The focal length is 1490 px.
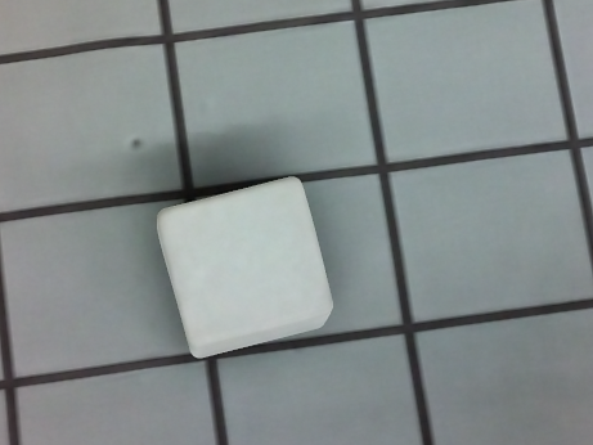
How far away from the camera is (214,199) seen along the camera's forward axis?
32.8 cm

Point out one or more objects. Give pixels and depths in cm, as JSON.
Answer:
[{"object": "white block", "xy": [215, 243], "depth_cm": 32.6}]

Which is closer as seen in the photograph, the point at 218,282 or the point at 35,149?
the point at 218,282

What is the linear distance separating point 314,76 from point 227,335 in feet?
0.246

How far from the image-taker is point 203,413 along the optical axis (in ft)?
1.133

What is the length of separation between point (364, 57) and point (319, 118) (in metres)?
0.019

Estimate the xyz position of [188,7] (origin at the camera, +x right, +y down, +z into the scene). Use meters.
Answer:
(-0.027, -0.053, 0.366)

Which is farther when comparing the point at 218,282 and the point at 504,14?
the point at 504,14

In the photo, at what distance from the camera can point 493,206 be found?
1.178ft

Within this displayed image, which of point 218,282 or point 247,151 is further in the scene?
point 247,151

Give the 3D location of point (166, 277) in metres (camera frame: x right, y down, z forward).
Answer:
(-0.031, 0.013, 0.352)

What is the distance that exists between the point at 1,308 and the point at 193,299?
0.175ft

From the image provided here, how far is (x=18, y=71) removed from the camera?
1.182 ft

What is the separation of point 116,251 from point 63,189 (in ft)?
0.064

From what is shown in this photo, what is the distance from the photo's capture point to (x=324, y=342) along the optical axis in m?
0.351

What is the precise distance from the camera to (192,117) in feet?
1.182

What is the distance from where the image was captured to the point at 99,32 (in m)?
0.362

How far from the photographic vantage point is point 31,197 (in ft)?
1.159
